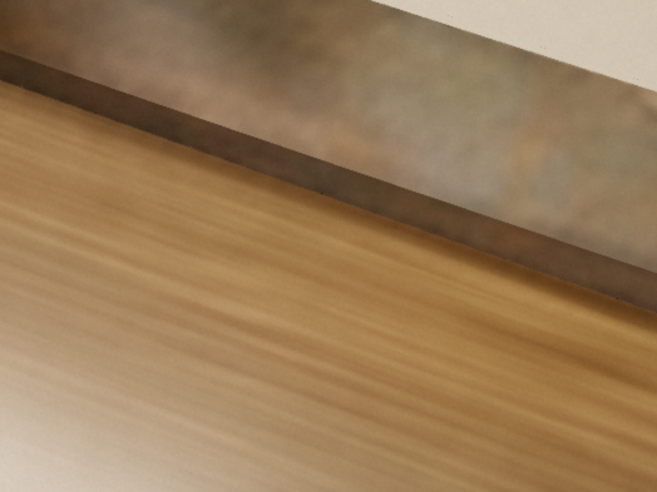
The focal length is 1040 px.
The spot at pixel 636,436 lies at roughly 18.8 centimeters from the camera.
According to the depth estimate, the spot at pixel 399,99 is 20.5 centimeters from the camera.
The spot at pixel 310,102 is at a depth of 20.4 centimeters.
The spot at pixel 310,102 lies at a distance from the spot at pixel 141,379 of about 6.3 centimeters.
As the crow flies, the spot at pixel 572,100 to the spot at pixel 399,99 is 3.4 centimeters.
